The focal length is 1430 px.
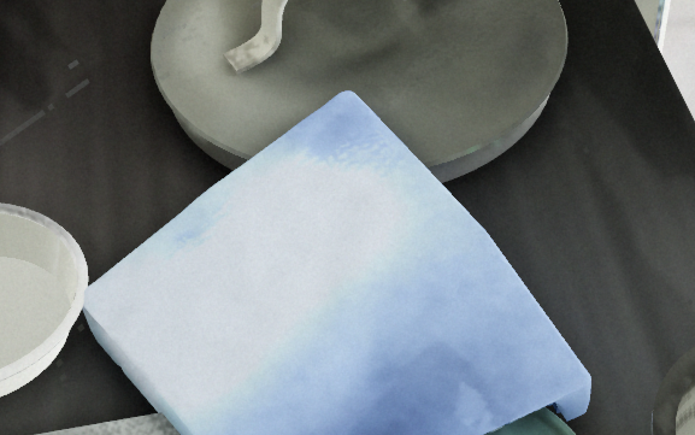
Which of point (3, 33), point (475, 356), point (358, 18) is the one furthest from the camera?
point (3, 33)

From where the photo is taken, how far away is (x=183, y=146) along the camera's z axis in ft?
2.05

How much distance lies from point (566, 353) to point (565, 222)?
9.7cm

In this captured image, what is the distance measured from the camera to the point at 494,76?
0.61 meters

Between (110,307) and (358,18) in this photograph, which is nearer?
(110,307)

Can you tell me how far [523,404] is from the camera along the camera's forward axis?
48.8 centimetres

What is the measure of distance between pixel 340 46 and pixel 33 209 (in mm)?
150

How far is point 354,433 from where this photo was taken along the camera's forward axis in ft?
1.59

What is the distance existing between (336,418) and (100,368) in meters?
0.10

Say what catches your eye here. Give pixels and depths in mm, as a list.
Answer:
- blue block (442, 341): 509 mm

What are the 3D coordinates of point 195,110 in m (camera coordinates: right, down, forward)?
(-0.065, -0.046, 0.612)

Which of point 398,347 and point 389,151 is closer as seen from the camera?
point 398,347

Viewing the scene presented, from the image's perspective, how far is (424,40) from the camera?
0.63m

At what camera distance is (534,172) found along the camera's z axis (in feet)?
1.98

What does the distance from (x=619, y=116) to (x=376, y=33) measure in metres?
0.11

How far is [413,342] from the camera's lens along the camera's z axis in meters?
0.51

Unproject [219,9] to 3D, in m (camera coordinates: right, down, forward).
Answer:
(-0.059, -0.096, 0.655)

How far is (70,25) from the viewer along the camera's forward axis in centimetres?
69.1
